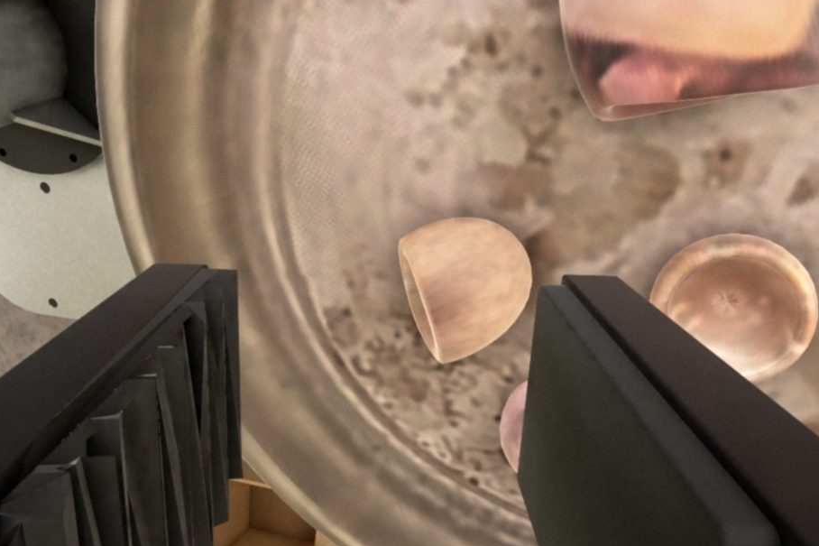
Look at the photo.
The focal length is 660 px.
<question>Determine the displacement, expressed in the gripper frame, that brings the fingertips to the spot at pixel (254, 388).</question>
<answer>The hand-frame displacement from the fingertips to the spot at pixel (254, 388) is 3.6 cm left, 4.7 cm down and 9.2 cm forward.</answer>
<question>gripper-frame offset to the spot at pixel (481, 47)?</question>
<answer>The fingertips will meet the spot at pixel (481, 47) after a gripper-frame move of 2.0 cm right, 4.2 cm up and 7.6 cm forward.</answer>
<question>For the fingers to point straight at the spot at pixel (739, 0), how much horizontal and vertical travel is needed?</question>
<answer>Pointing the fingers straight at the spot at pixel (739, 0) calls for a shift of 4.8 cm right and 4.6 cm up.</answer>
